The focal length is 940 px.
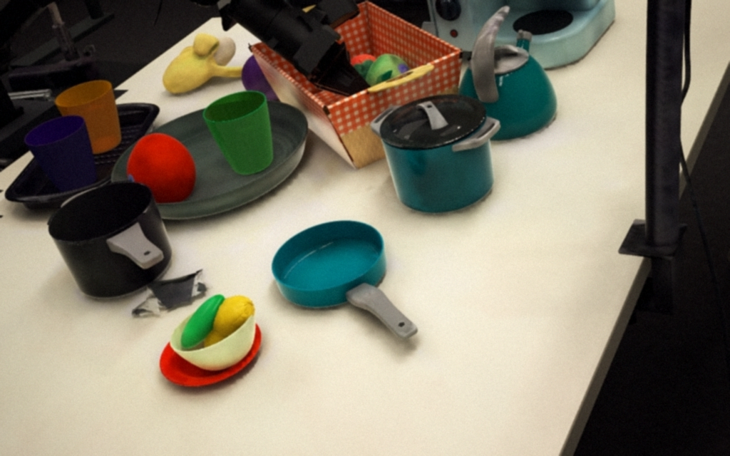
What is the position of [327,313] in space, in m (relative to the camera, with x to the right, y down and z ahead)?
(-0.035, 0.081, 0.889)

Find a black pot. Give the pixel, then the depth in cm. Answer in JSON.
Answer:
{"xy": [115, 248], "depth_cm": 94.0}

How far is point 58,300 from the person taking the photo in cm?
101.4

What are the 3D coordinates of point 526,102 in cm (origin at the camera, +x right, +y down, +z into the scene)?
(18.3, -14.3, 106.6)

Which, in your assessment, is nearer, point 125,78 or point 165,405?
point 165,405

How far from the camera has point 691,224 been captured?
2.163 m

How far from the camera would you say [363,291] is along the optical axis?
0.870 meters

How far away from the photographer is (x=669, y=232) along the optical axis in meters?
0.846

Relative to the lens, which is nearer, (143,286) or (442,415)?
(442,415)

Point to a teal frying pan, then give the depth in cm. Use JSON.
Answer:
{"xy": [361, 258], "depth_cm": 94.9}

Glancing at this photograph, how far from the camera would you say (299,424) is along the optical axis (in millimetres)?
773

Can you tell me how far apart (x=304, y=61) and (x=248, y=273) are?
25.8 cm

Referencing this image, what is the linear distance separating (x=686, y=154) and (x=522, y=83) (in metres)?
0.198

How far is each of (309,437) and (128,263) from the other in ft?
1.041

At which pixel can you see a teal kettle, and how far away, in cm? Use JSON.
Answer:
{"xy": [531, 111], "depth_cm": 107.0}

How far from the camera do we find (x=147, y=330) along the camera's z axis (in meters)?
0.930

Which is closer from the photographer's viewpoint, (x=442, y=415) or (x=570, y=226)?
(x=442, y=415)

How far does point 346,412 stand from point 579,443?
1.041 m

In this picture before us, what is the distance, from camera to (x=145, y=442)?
0.797 metres

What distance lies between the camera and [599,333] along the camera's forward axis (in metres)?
0.784
